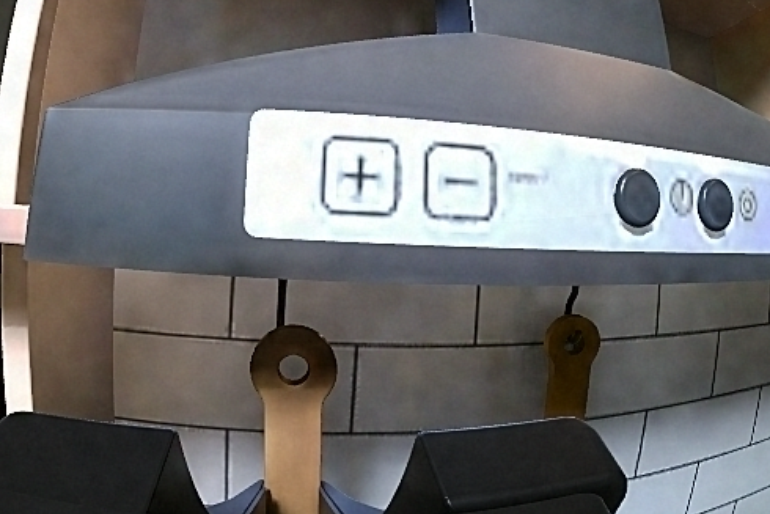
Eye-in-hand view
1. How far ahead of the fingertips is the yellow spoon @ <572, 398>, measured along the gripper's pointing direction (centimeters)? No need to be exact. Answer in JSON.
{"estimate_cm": 3}
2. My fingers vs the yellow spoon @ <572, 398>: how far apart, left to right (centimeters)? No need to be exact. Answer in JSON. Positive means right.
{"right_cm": 11}
